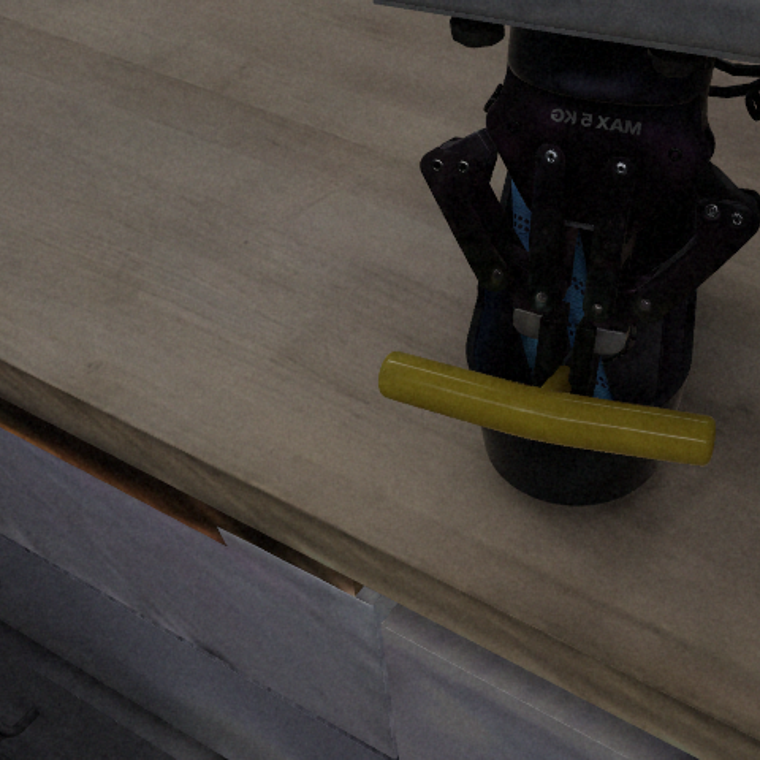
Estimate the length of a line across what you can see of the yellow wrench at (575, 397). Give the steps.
True size ≈ 12.7 cm
Edges: (381, 365), (713, 420)
Size in the image = sqrt((713 - 381)^2 + (420 - 365)^2) = 337 px
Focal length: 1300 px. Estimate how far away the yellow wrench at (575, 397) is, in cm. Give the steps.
Depth = focal length * true size / size in the image = 1300 * 12.7 / 337 = 49.0 cm
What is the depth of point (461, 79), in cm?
81.0
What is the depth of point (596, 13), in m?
0.370
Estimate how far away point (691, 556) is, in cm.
54.9
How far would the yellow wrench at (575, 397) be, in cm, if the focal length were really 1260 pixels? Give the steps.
Depth = focal length * true size / size in the image = 1260 * 12.7 / 337 = 47.5 cm
